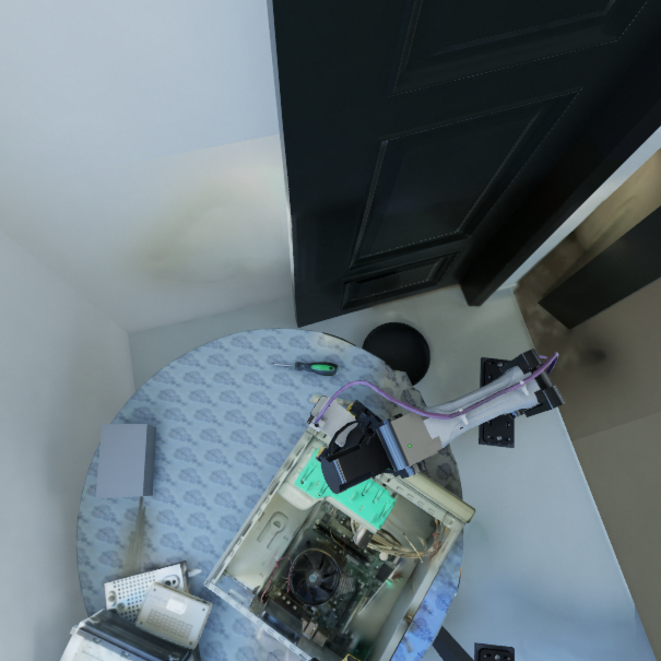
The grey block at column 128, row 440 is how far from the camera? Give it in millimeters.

1054 millimetres

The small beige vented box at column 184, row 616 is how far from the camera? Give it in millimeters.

964 millimetres

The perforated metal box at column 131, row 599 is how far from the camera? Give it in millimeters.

993 millimetres

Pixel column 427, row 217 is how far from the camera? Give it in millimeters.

1285 millimetres

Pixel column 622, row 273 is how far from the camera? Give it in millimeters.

1534 millimetres

